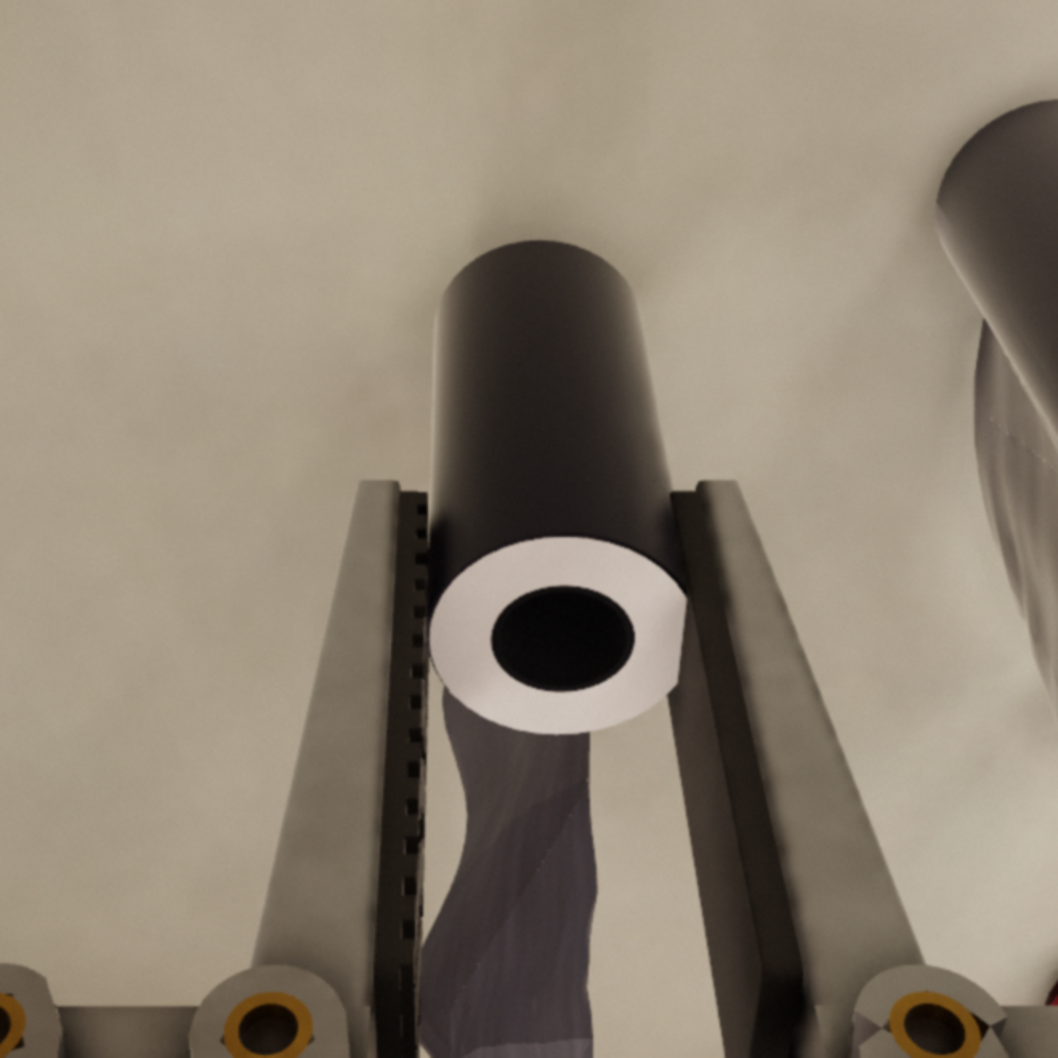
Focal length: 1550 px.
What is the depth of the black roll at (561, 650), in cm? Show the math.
True span ≈ 2.6 cm
Edges: (428, 648), (680, 652)
Span in the image = √((680 − 428)² + (652 − 648)²) = 252 px
Depth = focal length × true span ÷ span in the image = 1550 × 2.6 ÷ 252 = 16.0 cm
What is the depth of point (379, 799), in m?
0.13
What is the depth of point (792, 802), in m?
0.13
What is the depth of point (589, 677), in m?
0.16
